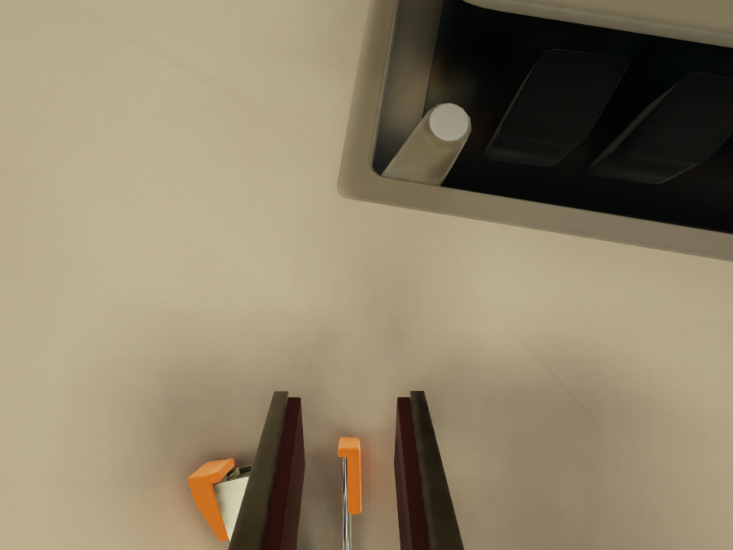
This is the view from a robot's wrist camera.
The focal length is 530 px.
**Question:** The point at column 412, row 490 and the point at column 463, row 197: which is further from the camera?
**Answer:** The point at column 463, row 197.

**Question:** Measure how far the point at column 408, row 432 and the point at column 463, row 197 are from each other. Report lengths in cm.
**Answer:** Roughly 9.0 cm.

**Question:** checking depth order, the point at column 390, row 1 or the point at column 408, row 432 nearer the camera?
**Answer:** The point at column 408, row 432.

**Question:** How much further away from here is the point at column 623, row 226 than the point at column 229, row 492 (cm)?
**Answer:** Roughly 2.8 cm.

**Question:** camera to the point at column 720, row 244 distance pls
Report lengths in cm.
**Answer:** Roughly 17.9 cm.

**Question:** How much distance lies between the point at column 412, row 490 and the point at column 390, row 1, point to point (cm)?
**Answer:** Roughly 16.1 cm.

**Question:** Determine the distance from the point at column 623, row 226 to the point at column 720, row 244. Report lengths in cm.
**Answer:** Roughly 3.2 cm.

